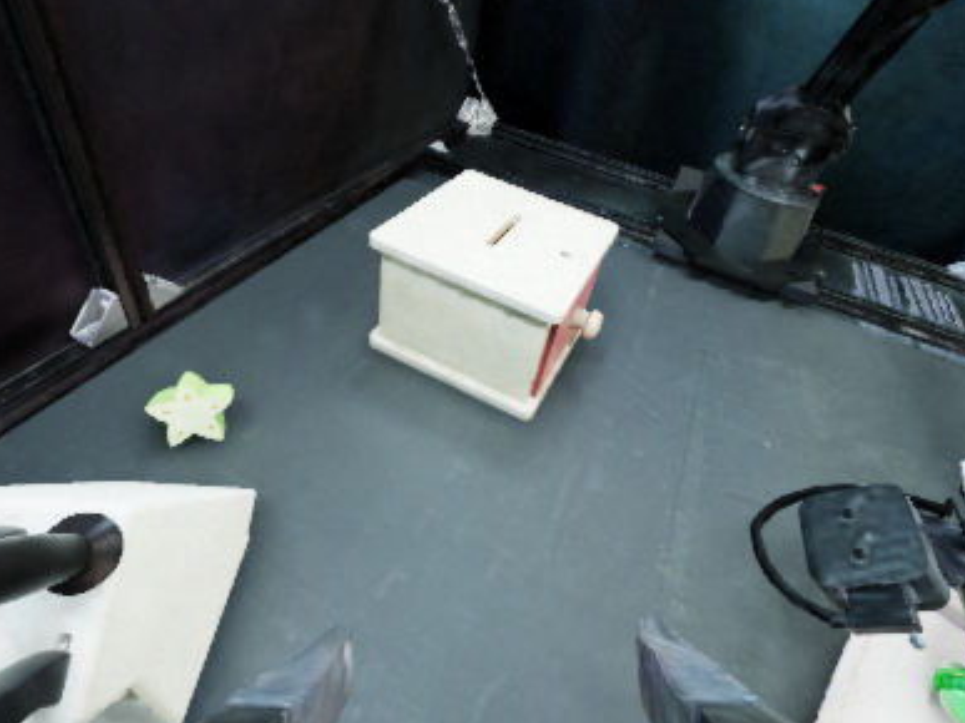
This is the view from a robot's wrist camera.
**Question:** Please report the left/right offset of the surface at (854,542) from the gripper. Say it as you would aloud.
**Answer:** sixteen centimetres to the right

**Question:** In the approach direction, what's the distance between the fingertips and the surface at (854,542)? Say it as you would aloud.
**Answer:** eleven centimetres

